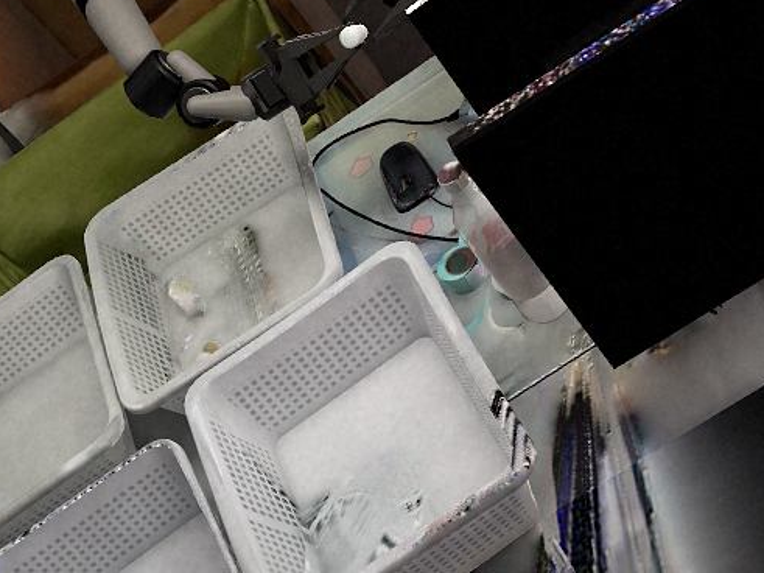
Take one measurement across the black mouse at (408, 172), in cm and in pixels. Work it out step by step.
True span ~ 6.1 cm
Edge pixels: (385, 187), (428, 161)
Span in pixels = sqrt((428 - 385)**2 + (187 - 161)**2) = 50 px
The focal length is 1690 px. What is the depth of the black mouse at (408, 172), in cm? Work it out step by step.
Depth = focal length * true span / span in pixels = 1690 * 6.1 / 50 = 206.2 cm
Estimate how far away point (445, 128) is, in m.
2.128
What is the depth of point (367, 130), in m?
2.212
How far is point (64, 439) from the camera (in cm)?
213.0
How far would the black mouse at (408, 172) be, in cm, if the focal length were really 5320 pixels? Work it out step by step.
Depth = focal length * true span / span in pixels = 5320 * 6.1 / 50 = 649.0 cm
